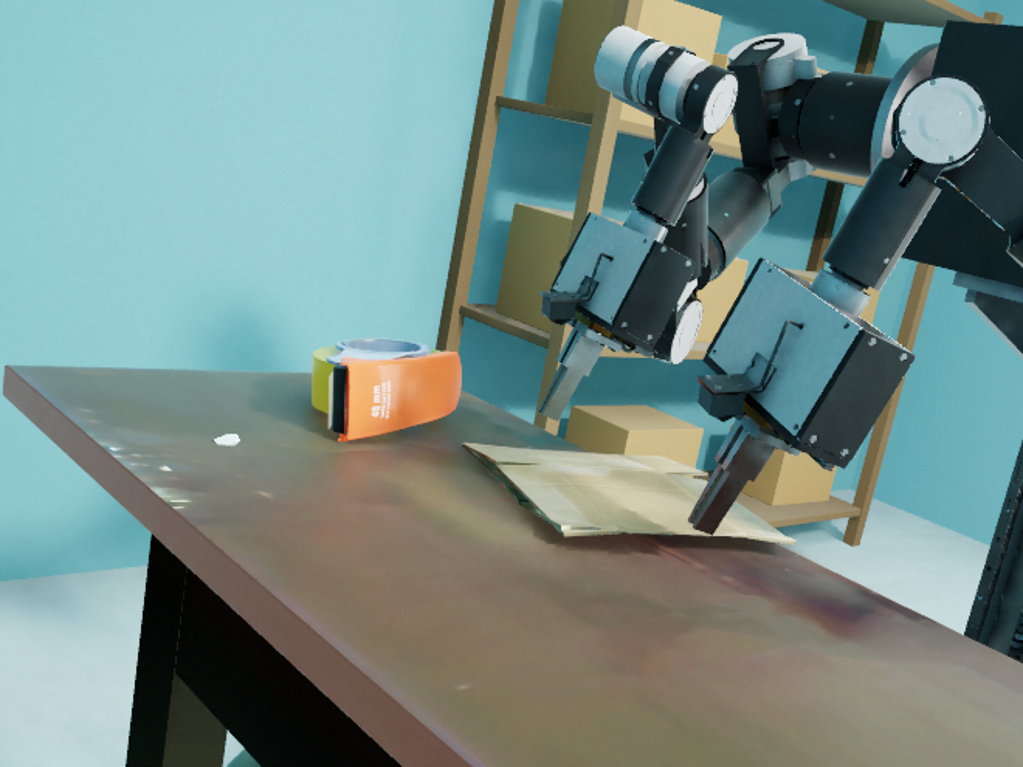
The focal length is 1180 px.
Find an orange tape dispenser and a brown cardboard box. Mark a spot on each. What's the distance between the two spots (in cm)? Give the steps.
Orange tape dispenser: at (413, 394), depth ≈ 97.7 cm
Brown cardboard box: at (585, 490), depth ≈ 89.1 cm
Difference in the image plane ≈ 16.3 cm
Depth difference = 97.7 − 89.1 = 8.6 cm
Straight-line distance = √(difference in the image plane² + depth difference²) = √(16.3² + 8.6²) = 18.4 cm
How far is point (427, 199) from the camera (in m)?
2.67
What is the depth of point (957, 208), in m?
1.25
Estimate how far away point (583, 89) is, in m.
2.58
